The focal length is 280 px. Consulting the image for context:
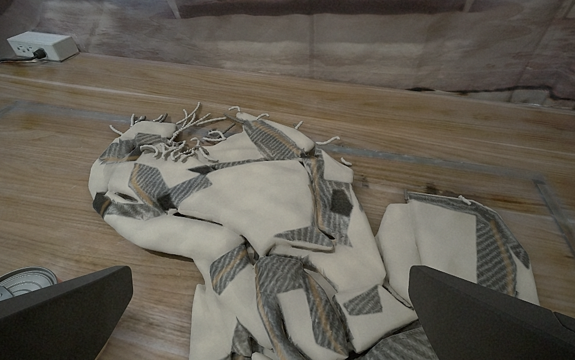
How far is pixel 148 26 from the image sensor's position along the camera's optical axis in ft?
2.254

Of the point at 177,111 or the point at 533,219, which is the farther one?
the point at 177,111

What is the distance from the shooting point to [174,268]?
353 mm

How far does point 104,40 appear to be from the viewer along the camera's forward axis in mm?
755

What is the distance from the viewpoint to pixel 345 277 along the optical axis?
0.316 m

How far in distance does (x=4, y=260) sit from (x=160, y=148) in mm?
240

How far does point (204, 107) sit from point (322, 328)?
0.509 metres

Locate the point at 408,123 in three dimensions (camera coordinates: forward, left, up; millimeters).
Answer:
(581, -250, 117)

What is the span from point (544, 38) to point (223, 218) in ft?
2.419

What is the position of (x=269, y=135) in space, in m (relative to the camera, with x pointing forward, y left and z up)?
(0.486, 0.032, 0.077)

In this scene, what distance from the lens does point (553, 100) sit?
0.627 metres

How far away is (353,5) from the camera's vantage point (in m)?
0.577

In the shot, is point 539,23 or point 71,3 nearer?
point 539,23

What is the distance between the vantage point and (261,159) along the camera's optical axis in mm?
456

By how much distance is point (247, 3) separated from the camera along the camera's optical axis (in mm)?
606

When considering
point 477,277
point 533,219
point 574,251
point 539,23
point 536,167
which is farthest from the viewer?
point 539,23

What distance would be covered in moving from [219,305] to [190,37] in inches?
25.17
